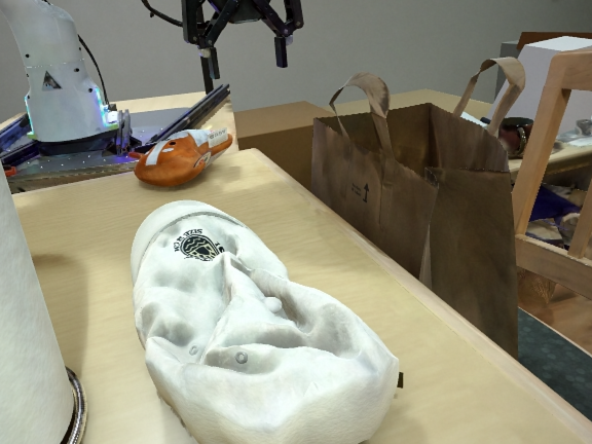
<question>Estimate depth: the white cap at 271,379. Give it in cm.</question>
<answer>Looks like 21.7 centimetres.</answer>
<question>The chair at 555,266 and the white cap at 271,379: distance in cm?</question>
<answer>About 74.1 centimetres apart.</answer>
<question>Let me know the depth of the chair at 555,266. Give it in cm.</question>
<answer>That's 80.9 centimetres.</answer>
<question>Compute the depth of the plush toy at 183,145 in camera coordinates. Give it in cm.</question>
<answer>Estimated at 60.6 centimetres.</answer>
